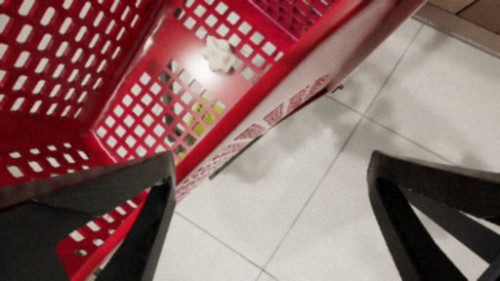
- wrist cam up-down from the gripper's centerline to the red shopping cart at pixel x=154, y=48: Up 0.014 meters.
- TCP lateral offset to the red shopping cart: Left 0.175 meters.
- the spot at pixel x=33, y=6 up/down offset (gripper frame): Up 0.070 meters.
